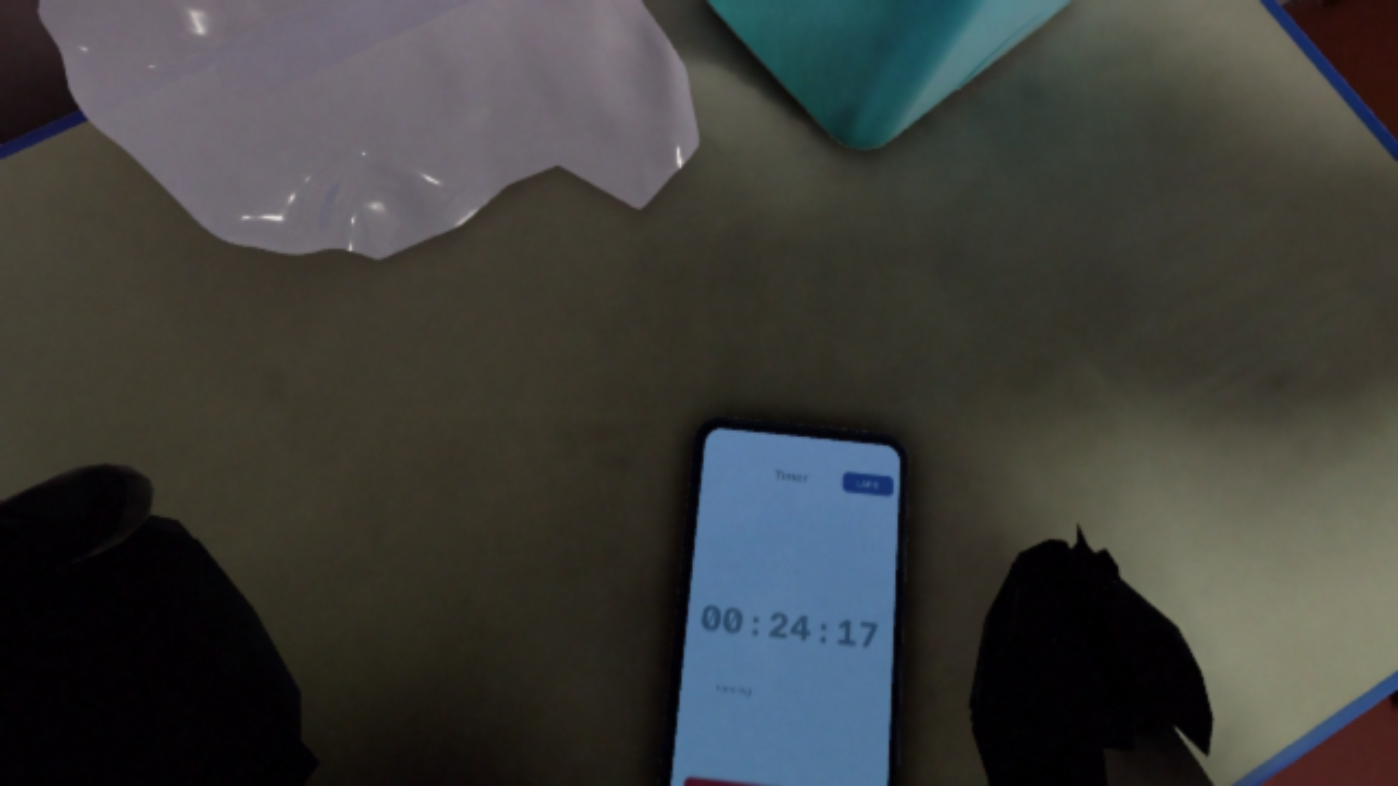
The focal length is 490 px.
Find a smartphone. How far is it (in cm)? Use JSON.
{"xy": [769, 614], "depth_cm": 16.6}
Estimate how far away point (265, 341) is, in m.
0.191
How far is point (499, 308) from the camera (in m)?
0.193
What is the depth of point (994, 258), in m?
0.197
